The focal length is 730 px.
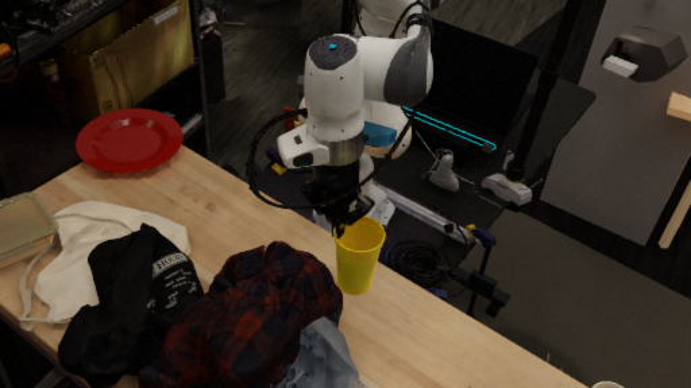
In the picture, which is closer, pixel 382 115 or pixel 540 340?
pixel 382 115

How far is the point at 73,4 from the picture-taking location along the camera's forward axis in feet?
6.974

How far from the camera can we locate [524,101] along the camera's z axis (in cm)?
213.5

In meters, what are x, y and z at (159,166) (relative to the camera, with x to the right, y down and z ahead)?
(-0.460, -0.069, 1.810)

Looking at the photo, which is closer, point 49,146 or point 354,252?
point 354,252

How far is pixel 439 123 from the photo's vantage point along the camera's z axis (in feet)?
6.705

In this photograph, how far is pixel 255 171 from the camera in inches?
81.70

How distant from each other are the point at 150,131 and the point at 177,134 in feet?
0.262

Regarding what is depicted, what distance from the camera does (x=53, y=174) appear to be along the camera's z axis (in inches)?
85.25

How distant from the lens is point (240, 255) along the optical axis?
4.696ft

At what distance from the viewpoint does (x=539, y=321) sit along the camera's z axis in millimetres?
2766

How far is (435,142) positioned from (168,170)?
74.2 cm

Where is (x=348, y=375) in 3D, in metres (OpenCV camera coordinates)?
(0.006, 0.341, 1.372)

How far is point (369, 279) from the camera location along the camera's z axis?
4.133 feet

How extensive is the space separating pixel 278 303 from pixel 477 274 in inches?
27.97

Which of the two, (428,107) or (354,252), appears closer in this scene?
(354,252)

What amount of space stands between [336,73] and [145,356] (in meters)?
0.682
